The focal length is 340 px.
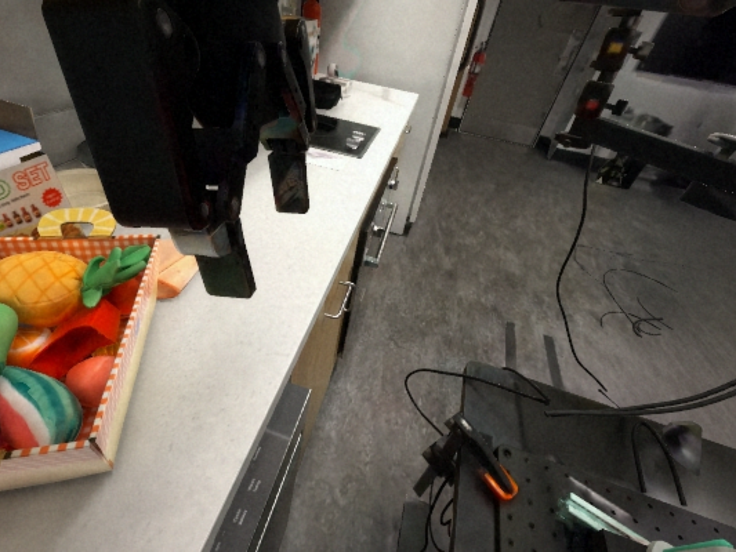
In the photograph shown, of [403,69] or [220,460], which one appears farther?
[403,69]

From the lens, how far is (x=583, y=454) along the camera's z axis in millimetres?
502

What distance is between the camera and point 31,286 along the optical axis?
0.326 meters

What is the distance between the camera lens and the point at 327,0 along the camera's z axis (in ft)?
5.316

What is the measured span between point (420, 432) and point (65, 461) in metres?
1.237

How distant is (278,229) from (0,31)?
21.97 inches

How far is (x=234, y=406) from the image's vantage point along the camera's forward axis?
37.3 centimetres

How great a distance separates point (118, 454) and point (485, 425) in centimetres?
45.4

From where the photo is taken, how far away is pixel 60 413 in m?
0.280

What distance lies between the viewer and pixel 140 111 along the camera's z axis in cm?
8.5

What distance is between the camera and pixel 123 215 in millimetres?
100

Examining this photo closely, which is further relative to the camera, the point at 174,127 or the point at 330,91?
the point at 330,91

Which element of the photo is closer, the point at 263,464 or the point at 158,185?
the point at 158,185

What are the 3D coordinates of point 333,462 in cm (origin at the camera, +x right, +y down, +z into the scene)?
(-12.3, 64.6, 117.7)

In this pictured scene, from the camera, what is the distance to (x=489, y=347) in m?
1.720

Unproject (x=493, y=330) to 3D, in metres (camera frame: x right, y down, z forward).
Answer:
(0.645, 0.283, 1.815)

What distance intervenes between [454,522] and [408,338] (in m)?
1.264

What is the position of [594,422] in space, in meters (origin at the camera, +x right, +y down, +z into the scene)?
(0.345, 0.226, 0.546)

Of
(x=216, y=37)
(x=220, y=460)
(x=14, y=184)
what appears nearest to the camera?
(x=216, y=37)

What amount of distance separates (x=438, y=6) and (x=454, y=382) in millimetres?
1697

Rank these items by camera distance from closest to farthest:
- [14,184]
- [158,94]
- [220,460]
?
[158,94]
[220,460]
[14,184]

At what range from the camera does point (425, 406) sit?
140.8cm

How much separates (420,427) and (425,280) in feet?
2.977
